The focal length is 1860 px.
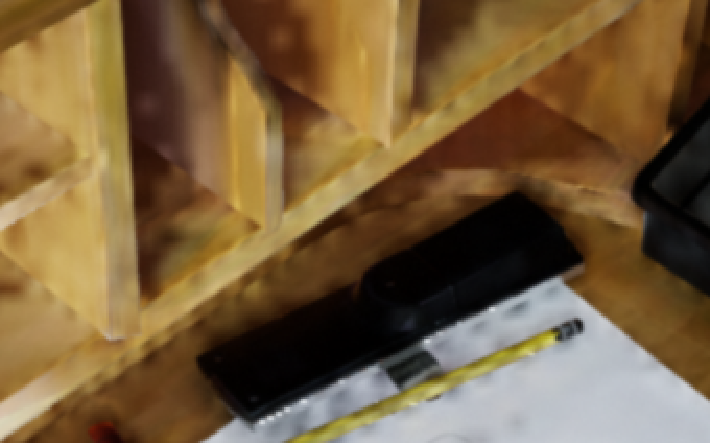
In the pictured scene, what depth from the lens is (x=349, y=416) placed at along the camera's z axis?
0.828 m

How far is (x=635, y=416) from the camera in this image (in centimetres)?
84.4

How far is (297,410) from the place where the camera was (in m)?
0.836

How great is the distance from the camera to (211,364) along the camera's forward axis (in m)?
0.847

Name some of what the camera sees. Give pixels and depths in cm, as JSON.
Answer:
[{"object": "yellow pencil", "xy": [537, 341], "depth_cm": 86.5}]

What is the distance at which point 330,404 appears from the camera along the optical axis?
84.6cm

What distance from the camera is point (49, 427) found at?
32.86 inches

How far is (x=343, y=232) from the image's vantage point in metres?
0.932

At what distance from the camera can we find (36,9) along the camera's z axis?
0.465 metres
